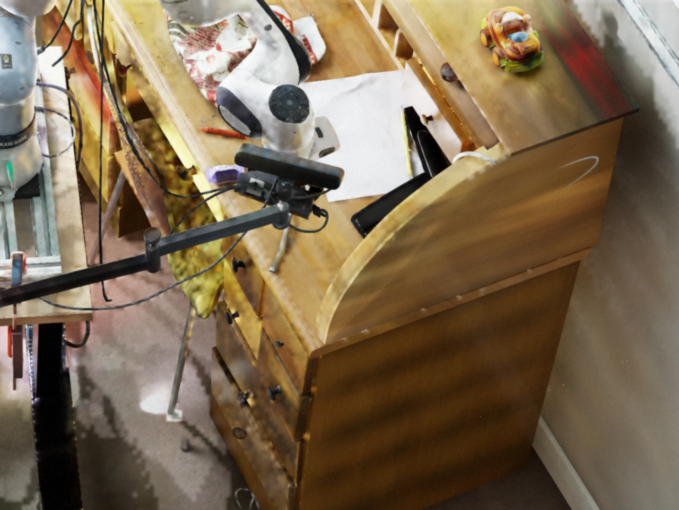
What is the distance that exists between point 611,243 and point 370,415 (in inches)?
21.73

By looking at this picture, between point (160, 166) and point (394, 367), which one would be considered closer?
point (394, 367)

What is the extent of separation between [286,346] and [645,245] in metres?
0.666

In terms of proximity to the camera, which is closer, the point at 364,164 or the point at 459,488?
the point at 364,164

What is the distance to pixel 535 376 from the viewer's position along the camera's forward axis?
5166 mm

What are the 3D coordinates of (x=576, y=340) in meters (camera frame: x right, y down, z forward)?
(0.455, 0.164, 5.146)

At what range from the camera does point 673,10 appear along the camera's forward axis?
4322 millimetres

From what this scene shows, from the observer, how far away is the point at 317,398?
4830mm

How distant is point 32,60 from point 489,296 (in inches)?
37.43

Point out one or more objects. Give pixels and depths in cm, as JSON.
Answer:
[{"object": "orange toy car", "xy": [496, 27], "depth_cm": 449.1}]

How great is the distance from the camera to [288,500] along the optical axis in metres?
5.117

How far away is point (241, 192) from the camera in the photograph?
456.3cm

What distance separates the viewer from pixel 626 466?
5.123 m

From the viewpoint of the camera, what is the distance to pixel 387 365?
4.856m

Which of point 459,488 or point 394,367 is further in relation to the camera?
point 459,488

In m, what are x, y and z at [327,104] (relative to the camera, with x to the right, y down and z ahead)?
(-0.022, -0.278, 4.981)

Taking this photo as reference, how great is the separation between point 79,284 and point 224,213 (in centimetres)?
71.0

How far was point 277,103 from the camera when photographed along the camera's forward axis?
443.1 cm
